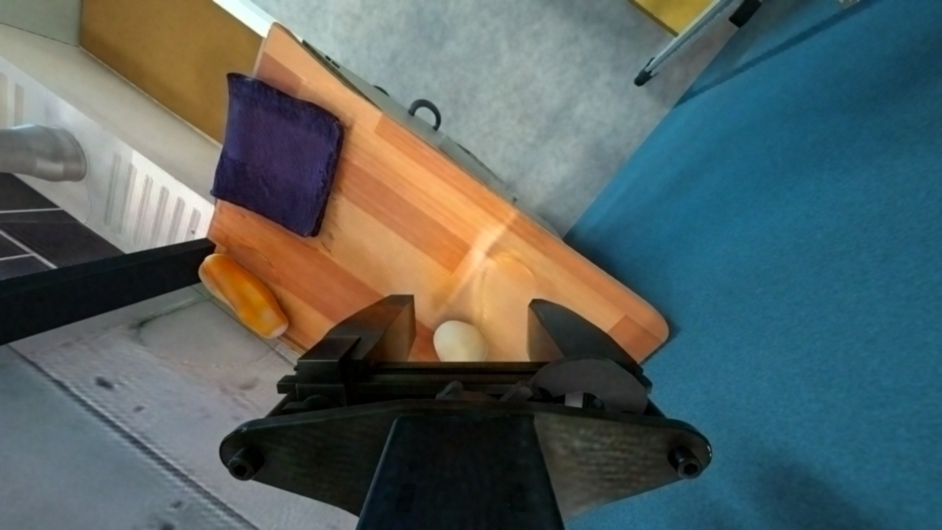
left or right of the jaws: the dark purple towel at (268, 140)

Left

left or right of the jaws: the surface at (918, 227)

Right

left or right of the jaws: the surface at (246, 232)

Left

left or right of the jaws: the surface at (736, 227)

Right

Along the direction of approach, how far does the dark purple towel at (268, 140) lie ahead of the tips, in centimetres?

13.1 centimetres

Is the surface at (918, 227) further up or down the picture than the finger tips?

Up

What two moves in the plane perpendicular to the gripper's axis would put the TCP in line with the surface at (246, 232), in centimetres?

Left 21.6 centimetres and up 2.7 centimetres

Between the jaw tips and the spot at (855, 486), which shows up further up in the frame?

The jaw tips

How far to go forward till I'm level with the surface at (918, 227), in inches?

0.9 inches

